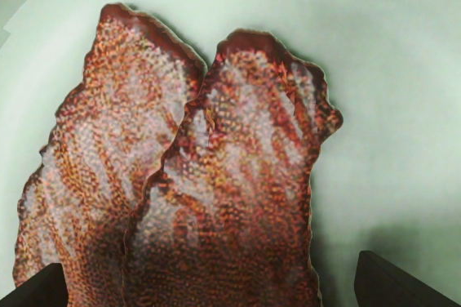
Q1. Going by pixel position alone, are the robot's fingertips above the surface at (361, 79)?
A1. No.

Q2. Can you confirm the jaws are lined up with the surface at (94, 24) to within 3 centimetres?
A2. No

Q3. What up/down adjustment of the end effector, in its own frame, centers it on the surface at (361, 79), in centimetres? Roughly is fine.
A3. It's 5 centimetres up in the gripper's frame.

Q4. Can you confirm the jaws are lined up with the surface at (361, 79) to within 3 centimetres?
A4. No

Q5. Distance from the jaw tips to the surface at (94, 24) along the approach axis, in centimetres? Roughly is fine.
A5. The surface at (94, 24) is 5 centimetres ahead.

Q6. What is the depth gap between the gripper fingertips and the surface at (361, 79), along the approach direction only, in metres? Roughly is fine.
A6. About 0.03 metres.

